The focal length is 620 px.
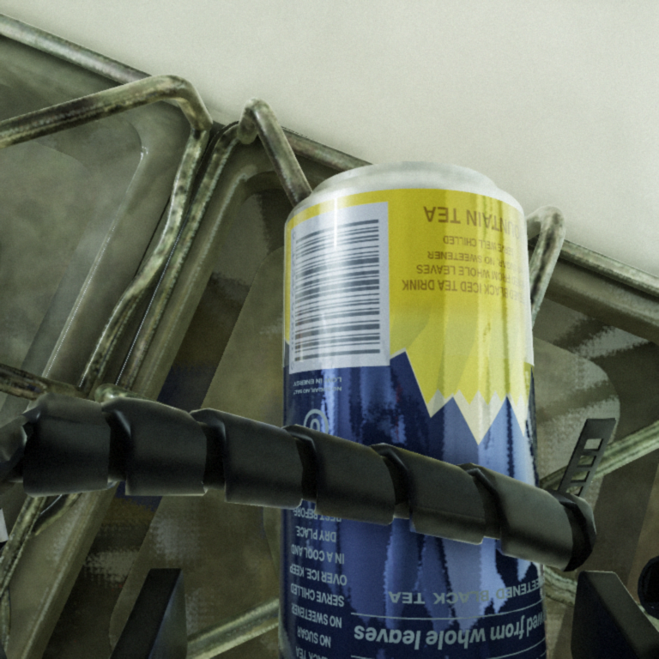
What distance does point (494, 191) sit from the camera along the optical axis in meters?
0.129

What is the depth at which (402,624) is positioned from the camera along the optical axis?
110 millimetres

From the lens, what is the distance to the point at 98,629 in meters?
0.205

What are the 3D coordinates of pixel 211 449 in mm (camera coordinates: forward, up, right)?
(78, -15, -15)

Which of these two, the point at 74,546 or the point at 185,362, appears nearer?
the point at 74,546

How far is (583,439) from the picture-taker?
0.136 metres

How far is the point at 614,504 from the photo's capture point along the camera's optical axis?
23.2 cm

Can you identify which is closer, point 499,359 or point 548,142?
point 499,359

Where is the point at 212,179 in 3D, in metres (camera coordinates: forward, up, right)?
(0.212, 0.051, -0.040)

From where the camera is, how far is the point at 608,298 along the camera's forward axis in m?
0.225

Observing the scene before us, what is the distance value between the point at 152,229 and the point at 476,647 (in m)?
0.161

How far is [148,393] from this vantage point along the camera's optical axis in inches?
7.99

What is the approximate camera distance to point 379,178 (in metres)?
0.125

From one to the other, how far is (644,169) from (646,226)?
2.2 centimetres

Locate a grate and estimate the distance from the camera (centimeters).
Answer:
[262,117], 18.3 centimeters

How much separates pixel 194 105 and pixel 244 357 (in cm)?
8.8

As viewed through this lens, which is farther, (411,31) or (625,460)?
(411,31)
